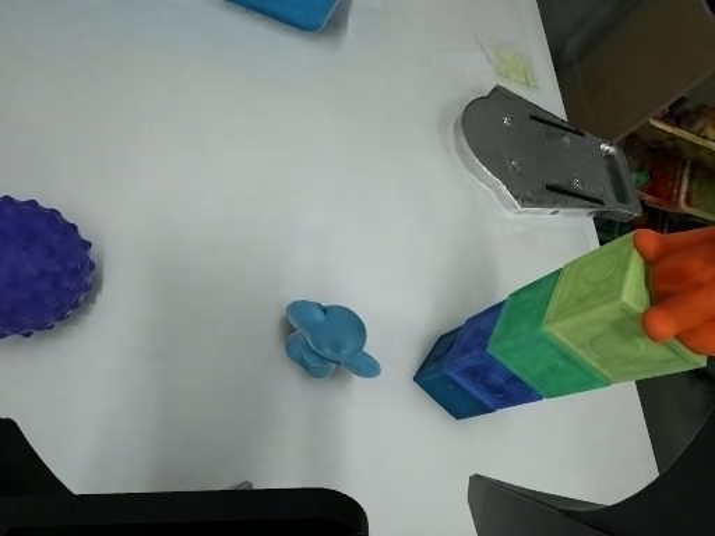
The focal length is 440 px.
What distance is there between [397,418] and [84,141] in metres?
0.344

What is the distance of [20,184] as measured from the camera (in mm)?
331

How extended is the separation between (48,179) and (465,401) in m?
0.370

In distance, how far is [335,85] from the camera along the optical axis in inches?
19.64

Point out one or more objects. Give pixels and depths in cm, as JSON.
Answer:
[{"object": "dark blue block", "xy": [457, 395], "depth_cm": 36.3}, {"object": "blue toy", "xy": [323, 341], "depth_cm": 28.7}, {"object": "light green block", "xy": [608, 334], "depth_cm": 23.0}]

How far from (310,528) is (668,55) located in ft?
3.753

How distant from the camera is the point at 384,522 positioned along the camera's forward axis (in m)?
0.333

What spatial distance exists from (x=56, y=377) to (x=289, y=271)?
182mm

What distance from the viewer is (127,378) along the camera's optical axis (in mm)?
307

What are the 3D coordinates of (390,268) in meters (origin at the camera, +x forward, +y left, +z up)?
(0.427, -0.032, -0.001)

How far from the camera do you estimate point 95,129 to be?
1.216ft

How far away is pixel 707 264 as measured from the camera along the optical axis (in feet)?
0.640

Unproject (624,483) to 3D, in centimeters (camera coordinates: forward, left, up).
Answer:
(43.1, -26.0, -21.0)

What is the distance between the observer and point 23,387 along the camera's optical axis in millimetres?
283

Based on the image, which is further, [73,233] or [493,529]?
[73,233]

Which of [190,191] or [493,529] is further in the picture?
[190,191]

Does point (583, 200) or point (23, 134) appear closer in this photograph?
point (23, 134)

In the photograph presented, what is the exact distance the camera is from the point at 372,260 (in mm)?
423
